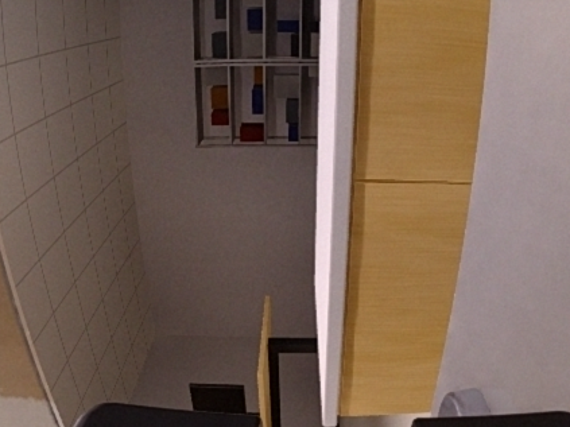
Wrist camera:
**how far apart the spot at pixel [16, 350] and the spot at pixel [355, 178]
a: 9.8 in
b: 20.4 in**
b

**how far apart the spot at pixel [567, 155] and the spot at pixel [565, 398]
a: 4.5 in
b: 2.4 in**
b

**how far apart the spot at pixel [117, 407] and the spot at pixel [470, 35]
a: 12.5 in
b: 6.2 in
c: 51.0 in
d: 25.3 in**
d

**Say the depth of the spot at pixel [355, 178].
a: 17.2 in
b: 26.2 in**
b

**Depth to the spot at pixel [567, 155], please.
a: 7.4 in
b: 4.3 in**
b

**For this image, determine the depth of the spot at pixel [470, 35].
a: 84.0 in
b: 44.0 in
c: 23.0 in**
c

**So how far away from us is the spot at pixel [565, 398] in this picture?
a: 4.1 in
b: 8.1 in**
a

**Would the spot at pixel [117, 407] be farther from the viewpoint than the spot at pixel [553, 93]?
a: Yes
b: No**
b

